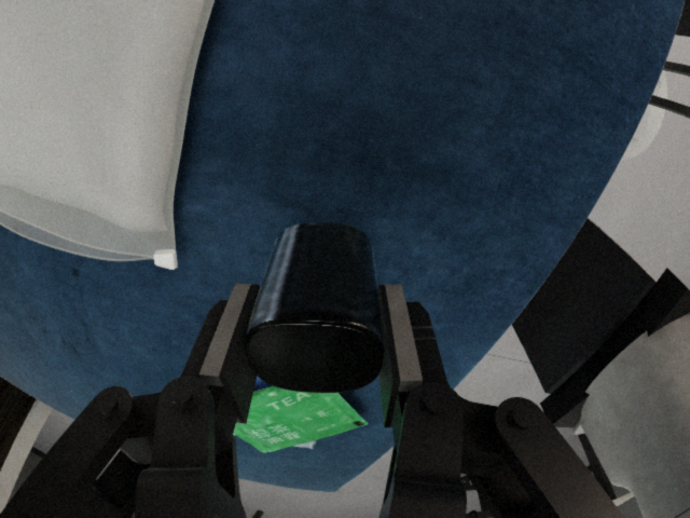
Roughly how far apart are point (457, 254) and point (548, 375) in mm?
193

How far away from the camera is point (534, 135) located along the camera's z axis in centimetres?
13.0

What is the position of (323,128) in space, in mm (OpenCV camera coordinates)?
(-9, -54, 131)

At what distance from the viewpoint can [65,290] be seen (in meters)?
0.18

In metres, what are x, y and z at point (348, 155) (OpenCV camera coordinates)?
(0.002, -0.044, 0.138)

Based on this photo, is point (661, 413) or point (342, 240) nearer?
point (342, 240)

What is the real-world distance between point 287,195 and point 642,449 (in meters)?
0.30

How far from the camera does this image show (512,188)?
0.14 metres

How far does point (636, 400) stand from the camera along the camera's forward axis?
16.6 cm

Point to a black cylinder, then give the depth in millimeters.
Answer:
(343, 339), 80 millimeters

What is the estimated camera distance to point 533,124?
0.13m

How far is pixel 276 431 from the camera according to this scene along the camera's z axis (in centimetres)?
22.3

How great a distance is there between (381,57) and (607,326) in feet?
0.86

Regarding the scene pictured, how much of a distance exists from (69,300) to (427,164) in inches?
9.92

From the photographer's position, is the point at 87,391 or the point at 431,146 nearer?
the point at 431,146

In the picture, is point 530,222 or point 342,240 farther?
point 530,222

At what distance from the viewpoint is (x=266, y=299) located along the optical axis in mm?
85

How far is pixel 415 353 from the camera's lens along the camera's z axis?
0.245 ft
